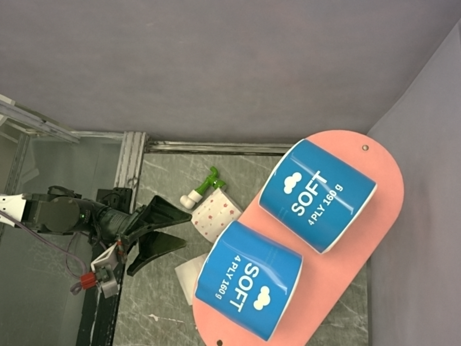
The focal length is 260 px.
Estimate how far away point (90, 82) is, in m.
0.638
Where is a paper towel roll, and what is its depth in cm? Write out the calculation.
Location: (257, 267)
Edge pixels: (207, 257), (290, 301)
Size in the image = √((290 - 207)² + (301 - 257)²) = 94 px
Actual size ≈ 10.2 cm
Depth = focal length · actual size / size in the image = 260 · 10.2 / 94 = 28.2 cm
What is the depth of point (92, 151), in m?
0.945
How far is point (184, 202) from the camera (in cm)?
77.3
